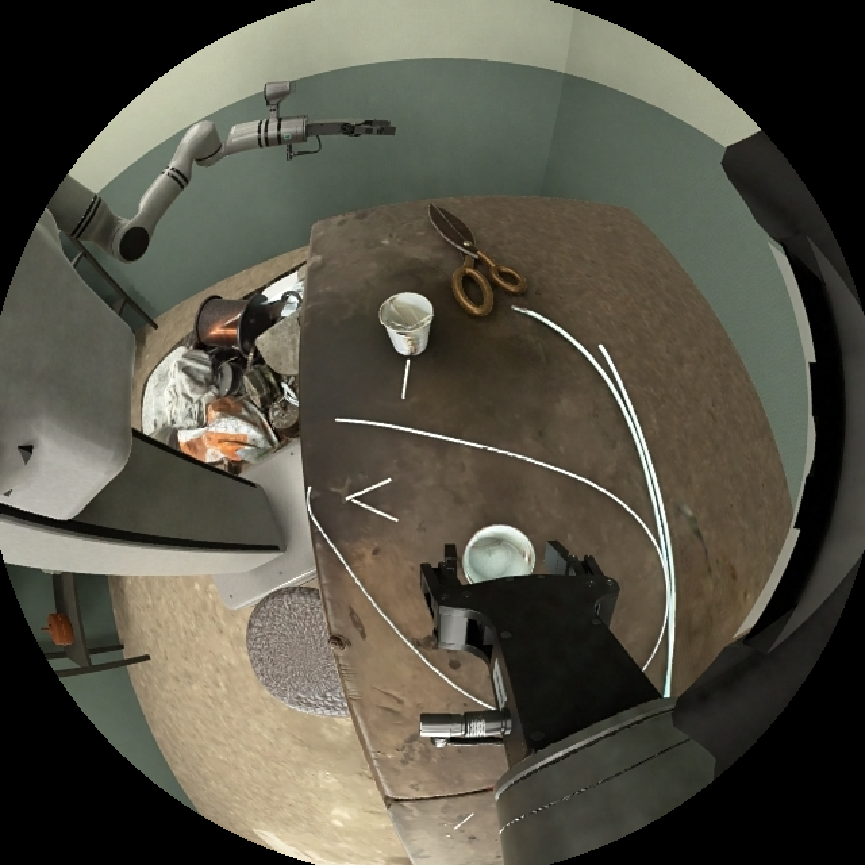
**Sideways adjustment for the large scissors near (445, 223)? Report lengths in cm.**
2.9 cm to the left.

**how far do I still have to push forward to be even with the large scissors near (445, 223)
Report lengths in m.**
0.218 m.

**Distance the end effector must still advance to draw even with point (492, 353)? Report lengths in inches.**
5.5 in.

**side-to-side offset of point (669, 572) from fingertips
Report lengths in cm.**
20.0 cm to the right.

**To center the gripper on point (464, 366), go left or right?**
Left.

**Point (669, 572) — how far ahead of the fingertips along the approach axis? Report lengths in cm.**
4.5 cm.

